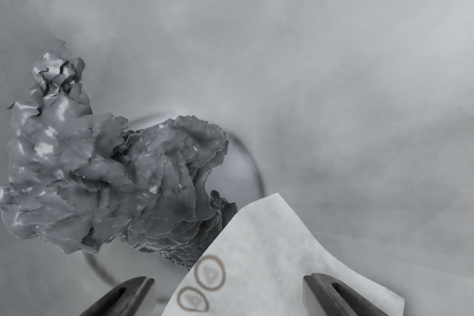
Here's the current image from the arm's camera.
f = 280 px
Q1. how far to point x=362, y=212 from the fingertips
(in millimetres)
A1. 102

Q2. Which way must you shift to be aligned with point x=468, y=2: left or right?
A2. right

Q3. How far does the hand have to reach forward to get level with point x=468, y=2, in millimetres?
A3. 7

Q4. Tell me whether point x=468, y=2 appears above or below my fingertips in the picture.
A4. above

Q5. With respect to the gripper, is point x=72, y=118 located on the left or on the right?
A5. left

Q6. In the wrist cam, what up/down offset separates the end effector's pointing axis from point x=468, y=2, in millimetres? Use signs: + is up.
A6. +92

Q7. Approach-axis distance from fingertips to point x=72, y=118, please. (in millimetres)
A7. 5

